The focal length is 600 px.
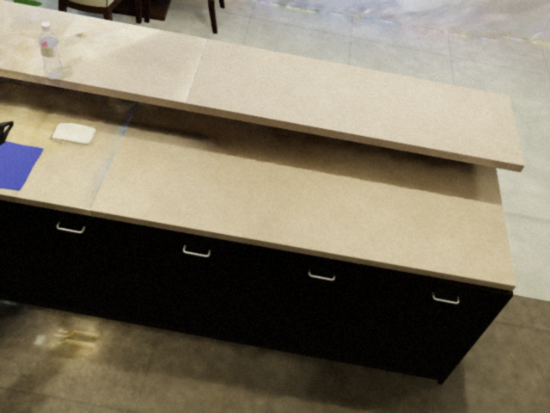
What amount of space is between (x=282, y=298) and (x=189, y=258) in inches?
16.65

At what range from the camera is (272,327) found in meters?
2.658

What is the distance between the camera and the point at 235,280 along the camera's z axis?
2427 millimetres

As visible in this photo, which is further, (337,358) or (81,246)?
(337,358)

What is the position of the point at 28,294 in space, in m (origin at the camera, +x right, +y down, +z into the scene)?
(-1.116, 0.399, 2.720)

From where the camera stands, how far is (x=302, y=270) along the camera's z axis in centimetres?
231.7

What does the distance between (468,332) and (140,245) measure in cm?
138.6

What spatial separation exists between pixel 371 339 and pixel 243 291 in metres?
0.618

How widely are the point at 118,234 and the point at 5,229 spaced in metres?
0.468

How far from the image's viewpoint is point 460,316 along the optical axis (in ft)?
7.904

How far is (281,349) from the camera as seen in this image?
111.73 inches

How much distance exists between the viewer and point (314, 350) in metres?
2.764

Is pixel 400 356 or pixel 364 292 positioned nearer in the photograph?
pixel 364 292

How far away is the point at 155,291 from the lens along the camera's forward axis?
2.562 m

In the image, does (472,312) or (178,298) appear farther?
(178,298)

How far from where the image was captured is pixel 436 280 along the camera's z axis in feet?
7.428

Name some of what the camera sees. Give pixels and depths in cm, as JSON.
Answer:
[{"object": "clear plastic bottle", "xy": [48, 44], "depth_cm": 219.5}, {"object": "cupboard door", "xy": [301, 298], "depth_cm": 245.9}, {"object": "white cloth", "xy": [62, 133], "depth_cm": 242.4}]

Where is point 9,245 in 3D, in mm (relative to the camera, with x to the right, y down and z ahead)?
(-1081, 159, 2448)
